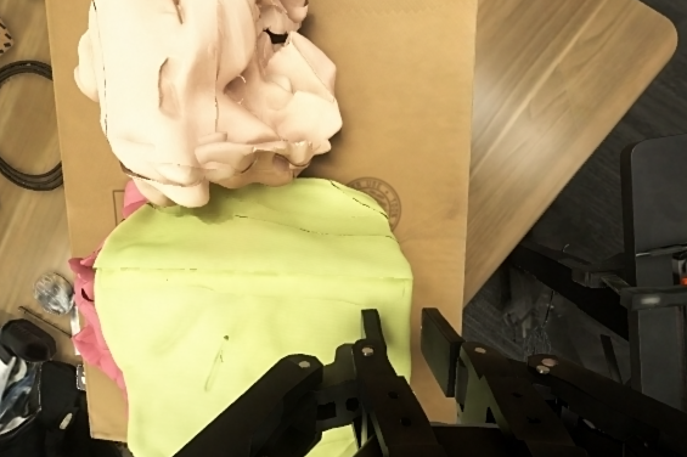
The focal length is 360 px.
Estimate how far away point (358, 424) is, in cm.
11.4
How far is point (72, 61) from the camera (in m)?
0.311
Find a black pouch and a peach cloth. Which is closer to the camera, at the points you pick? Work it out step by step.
Black pouch: pixel (16, 338), depth ≈ 65.0 cm
Peach cloth: pixel (227, 88), depth ≈ 23.6 cm
Comparison: 23.6 < 65.0
Closer to the camera: peach cloth
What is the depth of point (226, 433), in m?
0.085
